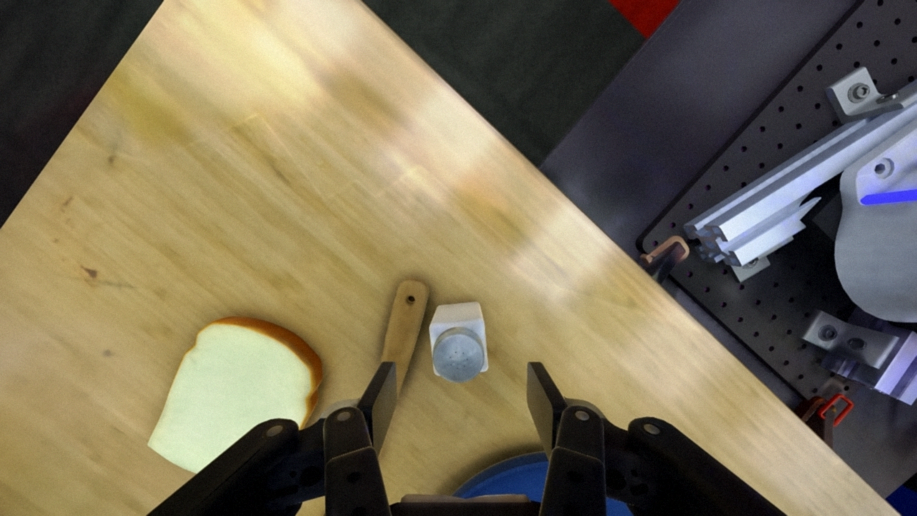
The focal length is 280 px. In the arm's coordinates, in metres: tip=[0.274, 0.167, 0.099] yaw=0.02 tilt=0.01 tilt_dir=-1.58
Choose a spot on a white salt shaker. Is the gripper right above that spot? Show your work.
White salt shaker: pixel (466, 317)
Going straight down, the gripper lands at: (461, 355)
Error right in the image ≈ 0.004 m
Error up in the image ≈ 0.014 m
Image right, in the arm's axes = (cos(yaw), sin(yaw)) = (cos(0.02), sin(0.02)) = (1.000, 0.020)
Image up, in the arm's axes = (-sin(yaw), cos(yaw)) = (-0.020, 1.000)
Move = error right * image right + error up * image up = 0.004 * (1.000, 0.020) + 0.014 * (-0.020, 1.000) = (0.004, 0.014) m
Goal = tip + move = (0.274, 0.167) + (0.004, 0.014) = (0.278, 0.181) m
Distance to move = sqrt(0.004^2 + 0.014^2) = 0.015 m
Lined up (within 0.02 m)? 0.015 < 0.02, so yes
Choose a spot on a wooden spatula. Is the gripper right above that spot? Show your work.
Wooden spatula: pixel (396, 346)
Going straight down, the gripper lands at: (461, 355)
Error right in the image ≈ -0.050 m
Error up in the image ≈ -0.021 m (measured in the arm's xy plane; from this camera angle, the point appears above the landing spot)
Image right, in the arm's axes = (cos(yaw), sin(yaw)) = (cos(0.02), sin(0.02)) = (1.000, 0.020)
Image up, in the arm's axes = (-sin(yaw), cos(yaw)) = (-0.020, 1.000)
Move = error right * image right + error up * image up = -0.050 * (1.000, 0.020) + (-0.021) * (-0.020, 1.000) = (-0.050, -0.022) m
Goal = tip + move = (0.274, 0.167) + (-0.050, -0.022) = (0.224, 0.145) m
Distance to move = sqrt((-0.050)^2 + (-0.022)^2) = 0.055 m
Lined up (within 0.02 m)? 0.055 >= 0.02, so no
